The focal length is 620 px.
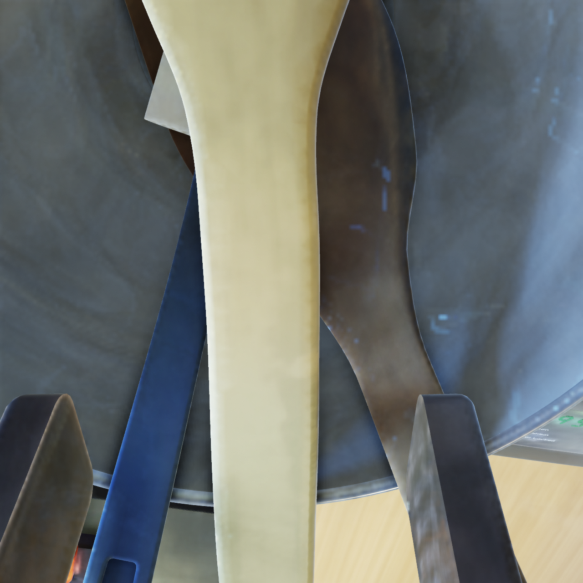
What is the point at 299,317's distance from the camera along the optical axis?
0.127 meters

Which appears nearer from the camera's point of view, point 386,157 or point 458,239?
point 386,157

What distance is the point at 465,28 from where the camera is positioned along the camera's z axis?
199mm

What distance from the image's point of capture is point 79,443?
0.088m

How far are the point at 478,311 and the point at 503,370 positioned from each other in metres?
0.021

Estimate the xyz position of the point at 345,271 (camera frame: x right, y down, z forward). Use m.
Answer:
(0.014, -0.005, 0.162)

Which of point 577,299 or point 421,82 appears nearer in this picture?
point 577,299

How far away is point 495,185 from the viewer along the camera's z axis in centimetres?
19.3

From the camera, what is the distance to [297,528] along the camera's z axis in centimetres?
15.7

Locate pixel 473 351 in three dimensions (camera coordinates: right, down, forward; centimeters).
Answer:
(4.9, 1.6, 16.7)

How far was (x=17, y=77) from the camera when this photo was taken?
0.191 m

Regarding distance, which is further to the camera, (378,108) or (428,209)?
(428,209)

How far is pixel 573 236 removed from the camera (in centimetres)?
15.6

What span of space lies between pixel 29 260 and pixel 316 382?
0.320 ft

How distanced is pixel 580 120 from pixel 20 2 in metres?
0.164

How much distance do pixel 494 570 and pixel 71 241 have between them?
0.559ft

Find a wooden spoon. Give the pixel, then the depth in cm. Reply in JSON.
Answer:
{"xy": [280, 63], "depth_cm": 10.3}

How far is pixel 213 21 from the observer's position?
9.9 centimetres
